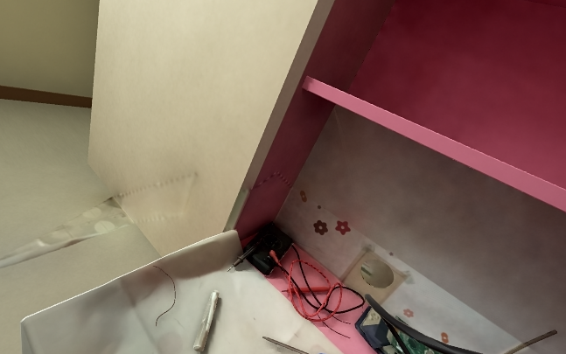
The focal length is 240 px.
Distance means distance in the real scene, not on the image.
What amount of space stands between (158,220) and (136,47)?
0.692 m

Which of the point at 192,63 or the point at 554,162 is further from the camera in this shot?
the point at 192,63

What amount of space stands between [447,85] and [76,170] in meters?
1.607

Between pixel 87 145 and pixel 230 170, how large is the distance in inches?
52.96

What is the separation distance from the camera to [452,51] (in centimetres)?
38.2

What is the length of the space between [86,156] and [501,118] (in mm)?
1799

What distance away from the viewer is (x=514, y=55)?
13.81 inches

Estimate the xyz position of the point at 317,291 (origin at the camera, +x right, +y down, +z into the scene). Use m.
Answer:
(0.057, 0.209, 0.427)

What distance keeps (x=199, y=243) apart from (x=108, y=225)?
0.923 m

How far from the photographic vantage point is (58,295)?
2.254 ft

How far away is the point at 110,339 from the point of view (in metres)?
0.231

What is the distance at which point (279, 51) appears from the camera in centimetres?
58.7

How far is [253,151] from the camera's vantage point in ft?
2.165

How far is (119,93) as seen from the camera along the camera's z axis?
3.297ft

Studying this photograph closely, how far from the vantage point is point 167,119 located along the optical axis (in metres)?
0.846

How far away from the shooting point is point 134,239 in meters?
0.994

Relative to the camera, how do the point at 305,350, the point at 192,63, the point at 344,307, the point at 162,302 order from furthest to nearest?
the point at 192,63 > the point at 344,307 > the point at 305,350 > the point at 162,302

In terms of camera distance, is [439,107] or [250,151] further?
[250,151]

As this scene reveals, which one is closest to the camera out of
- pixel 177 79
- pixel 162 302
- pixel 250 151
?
pixel 162 302

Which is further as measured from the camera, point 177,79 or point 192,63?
point 177,79

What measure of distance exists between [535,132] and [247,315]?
1.514 feet

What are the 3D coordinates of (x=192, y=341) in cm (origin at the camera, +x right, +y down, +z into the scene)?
(-11.1, 19.8, 26.7)

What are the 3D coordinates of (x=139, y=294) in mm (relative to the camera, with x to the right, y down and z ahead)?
(-185, 150, 279)
